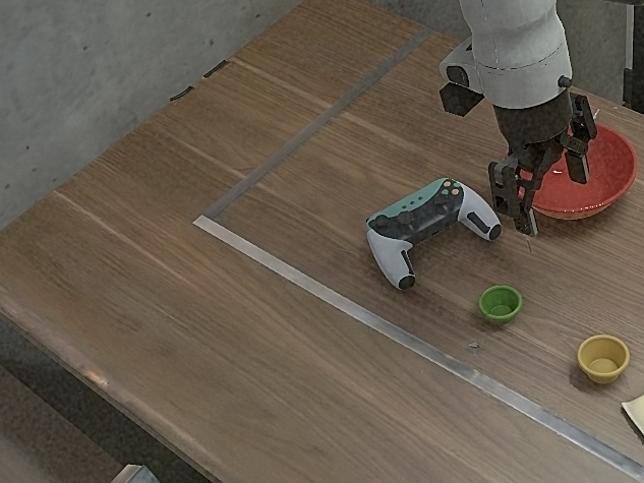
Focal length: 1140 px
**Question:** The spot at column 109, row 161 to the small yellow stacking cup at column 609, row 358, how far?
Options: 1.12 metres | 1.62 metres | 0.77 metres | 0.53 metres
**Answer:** 0.77 metres

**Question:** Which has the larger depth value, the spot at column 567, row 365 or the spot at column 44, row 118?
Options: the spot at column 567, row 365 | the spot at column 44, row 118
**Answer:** the spot at column 44, row 118

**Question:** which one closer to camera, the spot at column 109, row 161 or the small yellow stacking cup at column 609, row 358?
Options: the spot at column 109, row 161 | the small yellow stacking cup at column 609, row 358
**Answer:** the small yellow stacking cup at column 609, row 358

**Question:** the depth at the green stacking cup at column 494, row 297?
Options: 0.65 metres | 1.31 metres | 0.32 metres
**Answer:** 1.31 metres

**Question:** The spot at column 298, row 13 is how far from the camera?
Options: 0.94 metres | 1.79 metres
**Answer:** 1.79 metres

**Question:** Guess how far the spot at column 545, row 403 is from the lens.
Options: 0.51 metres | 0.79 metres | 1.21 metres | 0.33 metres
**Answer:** 1.21 metres

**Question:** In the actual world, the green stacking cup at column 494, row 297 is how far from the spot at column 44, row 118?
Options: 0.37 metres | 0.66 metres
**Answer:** 0.66 metres

